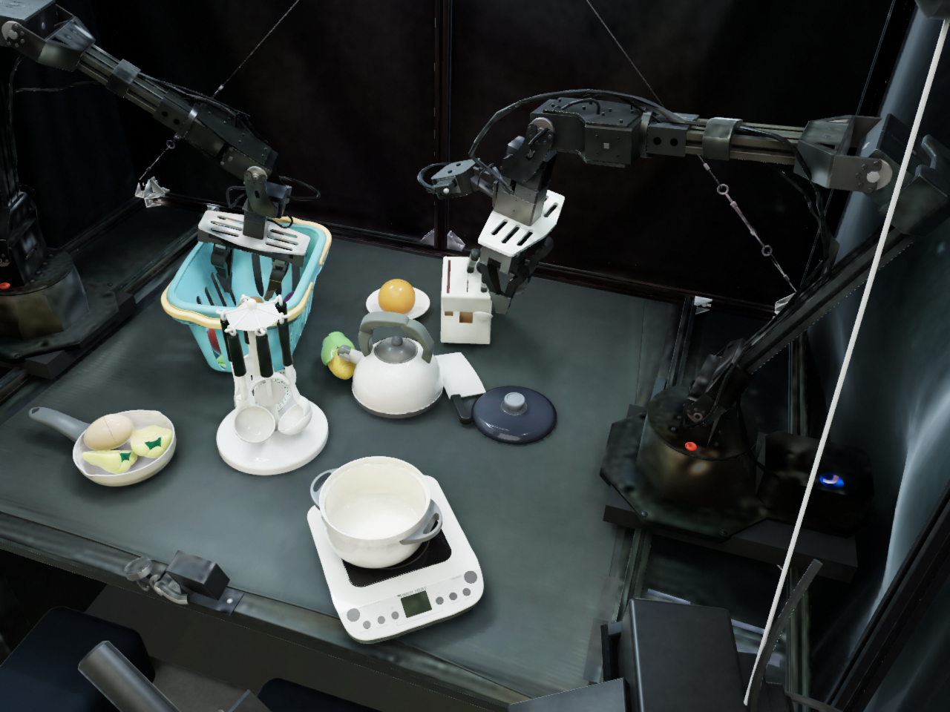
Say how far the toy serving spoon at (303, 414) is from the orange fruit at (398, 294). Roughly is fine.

28 centimeters

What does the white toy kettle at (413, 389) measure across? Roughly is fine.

12 centimeters

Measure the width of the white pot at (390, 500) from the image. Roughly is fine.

12 centimeters

